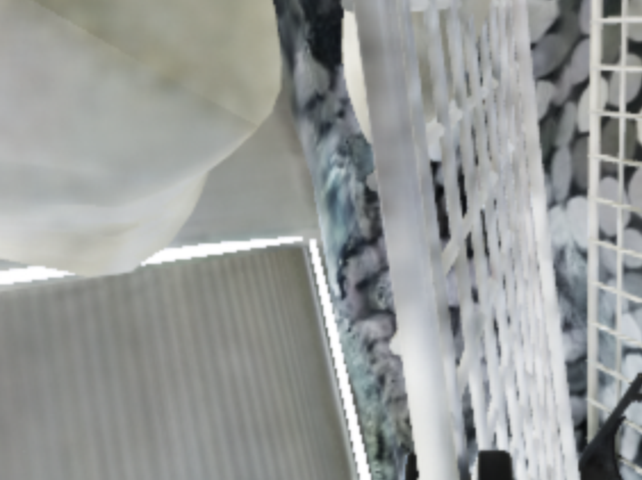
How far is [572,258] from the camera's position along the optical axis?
2.392 ft

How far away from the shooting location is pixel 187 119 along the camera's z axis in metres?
0.07

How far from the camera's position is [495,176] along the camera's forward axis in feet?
0.83

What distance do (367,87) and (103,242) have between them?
4.7cm

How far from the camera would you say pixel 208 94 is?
2.75 inches

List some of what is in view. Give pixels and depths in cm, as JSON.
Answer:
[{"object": "wire shelf", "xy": [410, 267], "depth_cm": 12.6}]

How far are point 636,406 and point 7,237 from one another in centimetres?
67.0

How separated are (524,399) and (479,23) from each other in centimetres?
12.5

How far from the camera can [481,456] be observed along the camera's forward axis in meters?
0.15

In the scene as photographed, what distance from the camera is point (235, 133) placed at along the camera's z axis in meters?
0.08

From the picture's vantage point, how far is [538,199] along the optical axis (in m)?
0.36

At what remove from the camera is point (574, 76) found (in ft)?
2.35

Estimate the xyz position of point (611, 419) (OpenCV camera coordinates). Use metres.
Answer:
(0.178, 0.111, 0.492)

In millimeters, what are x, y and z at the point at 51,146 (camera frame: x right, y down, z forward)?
(-20, -7, 68)
